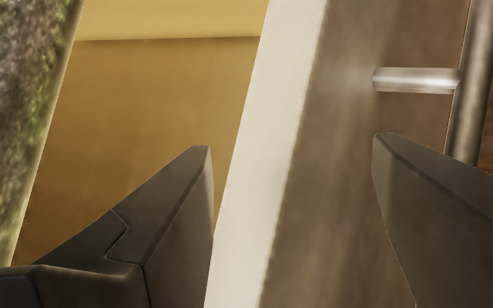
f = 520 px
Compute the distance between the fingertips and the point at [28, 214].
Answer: roughly 12.2 in
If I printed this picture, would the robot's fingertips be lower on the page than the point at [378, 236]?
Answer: no
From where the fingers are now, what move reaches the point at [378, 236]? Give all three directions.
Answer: 1.5 in to the right / 2.3 in down / 2.0 in forward
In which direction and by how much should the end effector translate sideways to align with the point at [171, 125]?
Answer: 2.1 in to the left
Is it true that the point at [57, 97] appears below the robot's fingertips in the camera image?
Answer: no
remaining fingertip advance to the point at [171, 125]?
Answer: roughly 7.4 in
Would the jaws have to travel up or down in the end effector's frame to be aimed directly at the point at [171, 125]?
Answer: down
